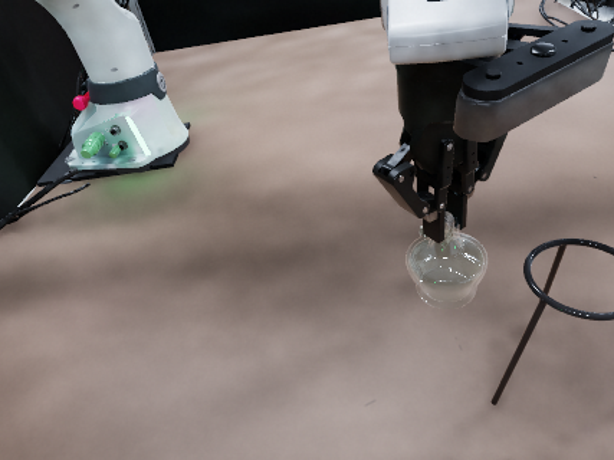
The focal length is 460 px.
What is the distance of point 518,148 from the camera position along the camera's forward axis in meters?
0.709

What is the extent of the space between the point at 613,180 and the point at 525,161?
117 mm

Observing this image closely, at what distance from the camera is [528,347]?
43.8 centimetres

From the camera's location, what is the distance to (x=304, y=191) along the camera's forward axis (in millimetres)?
714

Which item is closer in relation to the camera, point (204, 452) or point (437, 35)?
point (437, 35)

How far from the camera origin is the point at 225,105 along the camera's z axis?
1035 millimetres

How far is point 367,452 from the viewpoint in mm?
389

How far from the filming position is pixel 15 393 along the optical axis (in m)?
0.505

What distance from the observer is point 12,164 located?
82.2cm

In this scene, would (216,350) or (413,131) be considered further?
(216,350)

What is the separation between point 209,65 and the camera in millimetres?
1277

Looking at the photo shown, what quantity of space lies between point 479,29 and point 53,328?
1.847 ft

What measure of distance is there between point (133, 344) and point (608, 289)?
520 mm

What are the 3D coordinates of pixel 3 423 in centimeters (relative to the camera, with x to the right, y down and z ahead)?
(-30.3, 19.4, 47.7)

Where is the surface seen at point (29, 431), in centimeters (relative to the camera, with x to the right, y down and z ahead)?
(-27.0, 19.7, 46.4)

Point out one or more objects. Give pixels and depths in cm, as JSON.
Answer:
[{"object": "clear glass vessel", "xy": [456, 258], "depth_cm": 43.0}, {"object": "black tripod", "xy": [568, 242], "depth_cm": 36.1}]

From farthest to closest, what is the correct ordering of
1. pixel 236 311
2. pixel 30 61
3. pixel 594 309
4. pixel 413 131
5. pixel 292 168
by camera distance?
pixel 30 61, pixel 292 168, pixel 236 311, pixel 594 309, pixel 413 131

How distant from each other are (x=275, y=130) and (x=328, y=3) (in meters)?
0.714
